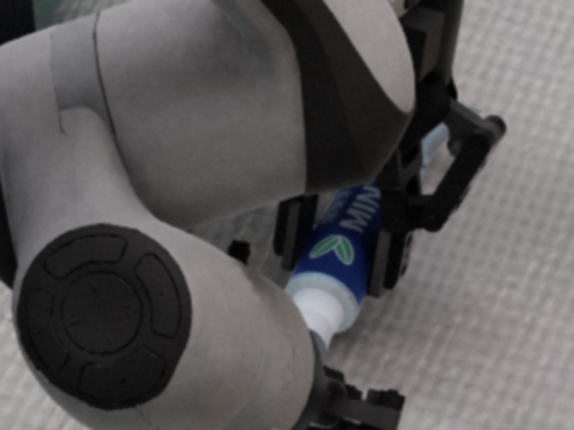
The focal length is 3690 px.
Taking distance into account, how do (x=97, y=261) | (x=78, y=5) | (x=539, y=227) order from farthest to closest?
(x=78, y=5) > (x=539, y=227) > (x=97, y=261)

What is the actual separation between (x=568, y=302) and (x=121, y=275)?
44.9cm

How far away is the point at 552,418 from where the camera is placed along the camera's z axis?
1.768 m

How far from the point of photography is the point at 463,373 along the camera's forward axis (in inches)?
70.47

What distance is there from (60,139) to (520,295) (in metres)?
0.423

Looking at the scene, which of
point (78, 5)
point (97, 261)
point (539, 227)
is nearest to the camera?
point (97, 261)

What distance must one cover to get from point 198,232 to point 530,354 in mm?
184

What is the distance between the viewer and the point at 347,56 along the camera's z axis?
144.9cm

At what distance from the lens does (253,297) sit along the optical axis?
1.487 meters

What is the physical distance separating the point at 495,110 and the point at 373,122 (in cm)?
45.9

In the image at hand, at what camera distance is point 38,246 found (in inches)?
56.39

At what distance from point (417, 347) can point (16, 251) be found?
370 mm

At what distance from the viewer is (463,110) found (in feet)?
5.655

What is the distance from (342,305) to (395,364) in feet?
0.187

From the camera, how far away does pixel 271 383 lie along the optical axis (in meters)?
1.523

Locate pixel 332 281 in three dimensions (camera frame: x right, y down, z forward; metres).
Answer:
(0.022, 0.032, 1.749)

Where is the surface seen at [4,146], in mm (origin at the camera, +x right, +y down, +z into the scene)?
(-113, -27, 1476)

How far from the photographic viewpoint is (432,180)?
1.882 metres

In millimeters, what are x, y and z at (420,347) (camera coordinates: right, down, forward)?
(65, 65, 1802)

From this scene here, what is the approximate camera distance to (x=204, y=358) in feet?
4.693

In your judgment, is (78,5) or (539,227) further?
(78,5)

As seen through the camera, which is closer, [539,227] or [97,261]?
[97,261]

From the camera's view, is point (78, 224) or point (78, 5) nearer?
point (78, 224)
